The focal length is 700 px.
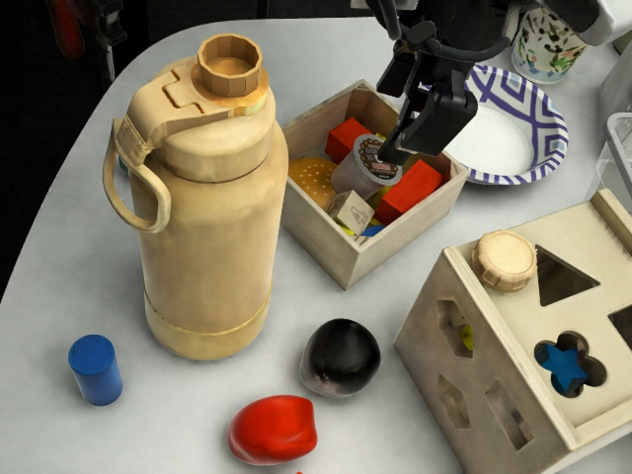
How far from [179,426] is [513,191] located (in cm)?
37.2

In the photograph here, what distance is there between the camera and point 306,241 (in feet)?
1.925

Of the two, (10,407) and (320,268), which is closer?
(10,407)

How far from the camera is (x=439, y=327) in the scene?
1.572 feet

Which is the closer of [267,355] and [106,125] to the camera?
[267,355]

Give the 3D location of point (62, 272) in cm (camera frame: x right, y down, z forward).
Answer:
(-20.1, 2.8, 55.9)

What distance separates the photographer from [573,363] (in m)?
0.519

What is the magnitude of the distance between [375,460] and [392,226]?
0.573ft

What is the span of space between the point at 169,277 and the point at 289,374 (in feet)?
0.479

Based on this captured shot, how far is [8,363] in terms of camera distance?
51.3 centimetres

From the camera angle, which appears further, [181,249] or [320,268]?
[320,268]

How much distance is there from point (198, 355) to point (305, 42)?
372mm

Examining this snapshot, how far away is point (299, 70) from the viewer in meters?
0.716

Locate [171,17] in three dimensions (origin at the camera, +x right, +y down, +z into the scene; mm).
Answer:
(-359, -545, 1747)

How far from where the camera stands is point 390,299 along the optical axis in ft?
1.914

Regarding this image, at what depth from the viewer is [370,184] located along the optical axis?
584 mm

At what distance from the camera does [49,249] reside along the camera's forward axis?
1.865 feet

